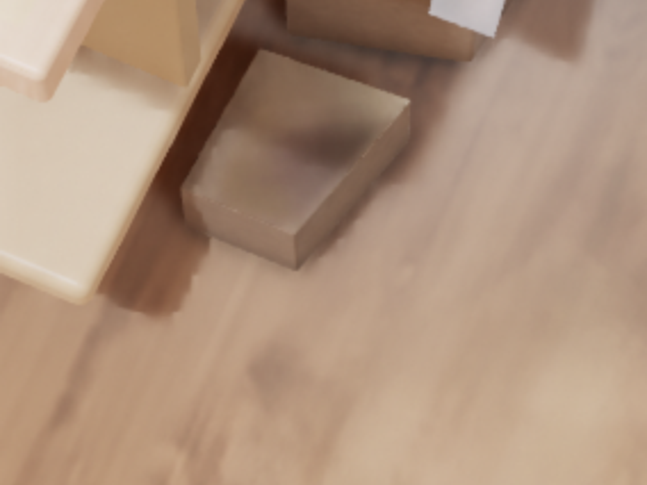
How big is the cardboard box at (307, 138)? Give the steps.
Physical size ≈ 11.2 cm
Endpoints: (244, 250), (343, 77)
Apparent size = √((343 - 244)² + (250 - 77)²) = 199 px
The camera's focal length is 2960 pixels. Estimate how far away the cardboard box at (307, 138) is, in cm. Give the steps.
Distance from the camera = focal length · physical size / apparent size = 2960 · 11.2 / 199 = 166.6 cm
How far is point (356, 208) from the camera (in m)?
1.690
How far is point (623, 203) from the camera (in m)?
1.704
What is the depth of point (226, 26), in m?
1.592
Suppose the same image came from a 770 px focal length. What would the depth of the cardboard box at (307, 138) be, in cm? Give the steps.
Distance from the camera = focal length · physical size / apparent size = 770 · 11.2 / 199 = 43.3 cm
